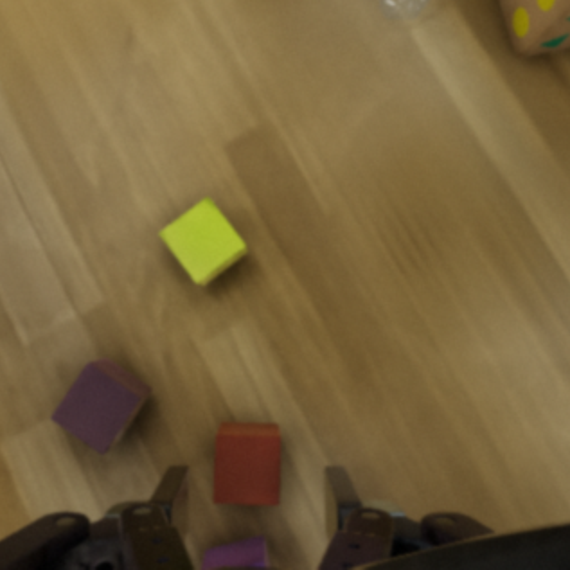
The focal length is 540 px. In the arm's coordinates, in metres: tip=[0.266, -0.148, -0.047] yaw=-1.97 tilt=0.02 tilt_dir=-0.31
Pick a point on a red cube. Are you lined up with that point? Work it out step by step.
Red cube: pixel (240, 443)
Going straight down, the gripper lands at: (257, 482)
Gap right in the image: about -0.006 m
Gap up in the image: about 0.014 m
Image right, in the arm's axes = (cos(yaw), sin(yaw)) = (cos(-1.97), sin(-1.97)) = (-0.389, -0.921)
Image up, in the arm's axes = (-sin(yaw), cos(yaw)) = (0.921, -0.389)
Move = gap right * image right + gap up * image up = -0.006 * (-0.389, -0.921) + 0.014 * (0.921, -0.389) = (0.015, 0.000) m
Target = tip + move = (0.266, -0.148) + (0.015, 0.000) = (0.281, -0.148) m
Distance to move = sqrt(0.015^2 + 0.000^2) = 0.015 m
Lined up (within 0.02 m)? 0.015 < 0.02, so yes
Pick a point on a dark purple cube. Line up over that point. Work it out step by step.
Dark purple cube: pixel (94, 409)
Going straight down, the gripper lands at: (257, 482)
Gap right in the image: about -0.063 m
Gap up in the image: about 0.026 m
Image right, in the arm's axes = (cos(yaw), sin(yaw)) = (cos(-1.97), sin(-1.97)) = (-0.389, -0.921)
Image up, in the arm's axes = (-sin(yaw), cos(yaw)) = (0.921, -0.389)
Move = gap right * image right + gap up * image up = -0.063 * (-0.389, -0.921) + 0.026 * (0.921, -0.389) = (0.048, 0.048) m
Target = tip + move = (0.266, -0.148) + (0.048, 0.048) = (0.314, -0.100) m
Distance to move = sqrt(0.048^2 + 0.048^2) = 0.068 m
Lined up before moving (within 0.02 m)? 0.068 >= 0.02, so no
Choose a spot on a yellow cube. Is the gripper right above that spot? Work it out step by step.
Yellow cube: pixel (204, 241)
Going straight down, the gripper lands at: (257, 482)
Gap right in the image: about -0.021 m
Gap up in the image: about 0.092 m
Image right, in the arm's axes = (cos(yaw), sin(yaw)) = (cos(-1.97), sin(-1.97)) = (-0.389, -0.921)
Image up, in the arm's axes = (-sin(yaw), cos(yaw)) = (0.921, -0.389)
Move = gap right * image right + gap up * image up = -0.021 * (-0.389, -0.921) + 0.092 * (0.921, -0.389) = (0.093, -0.016) m
Target = tip + move = (0.266, -0.148) + (0.093, -0.016) = (0.359, -0.164) m
Distance to move = sqrt(0.093^2 + (-0.016)^2) = 0.094 m
Lined up (within 0.02 m)? 0.094 >= 0.02, so no
